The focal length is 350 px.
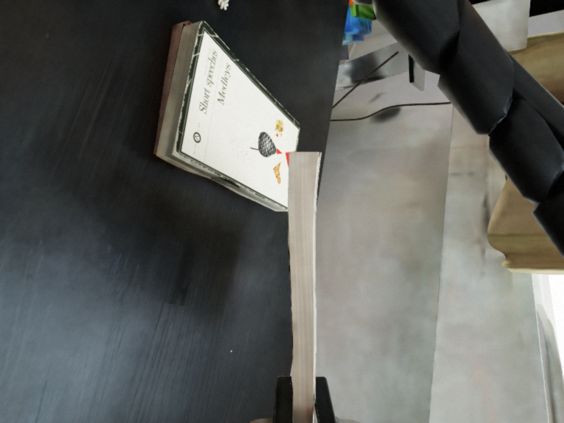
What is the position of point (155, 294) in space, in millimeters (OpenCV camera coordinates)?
(-95, 63, 266)

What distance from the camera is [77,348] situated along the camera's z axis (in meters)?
0.213

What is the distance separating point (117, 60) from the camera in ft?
0.766

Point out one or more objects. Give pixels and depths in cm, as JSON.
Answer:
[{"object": "white book", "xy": [302, 257], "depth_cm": 16.3}]

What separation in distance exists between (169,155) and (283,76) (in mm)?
251

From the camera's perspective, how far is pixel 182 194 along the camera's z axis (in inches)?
11.38

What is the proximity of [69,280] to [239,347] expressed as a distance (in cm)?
20.5

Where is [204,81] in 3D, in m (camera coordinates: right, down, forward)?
(-0.058, -0.097, 0.264)

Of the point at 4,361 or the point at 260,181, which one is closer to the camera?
the point at 4,361

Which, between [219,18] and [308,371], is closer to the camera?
[308,371]

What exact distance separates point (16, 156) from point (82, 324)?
10.4 cm

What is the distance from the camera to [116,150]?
0.234 m

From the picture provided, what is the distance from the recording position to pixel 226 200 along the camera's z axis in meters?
0.342

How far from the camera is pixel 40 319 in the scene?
19.4 centimetres

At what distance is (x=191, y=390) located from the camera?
0.994ft

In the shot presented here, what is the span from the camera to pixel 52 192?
0.199 metres

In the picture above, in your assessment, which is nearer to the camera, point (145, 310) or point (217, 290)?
point (145, 310)

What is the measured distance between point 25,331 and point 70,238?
0.054m
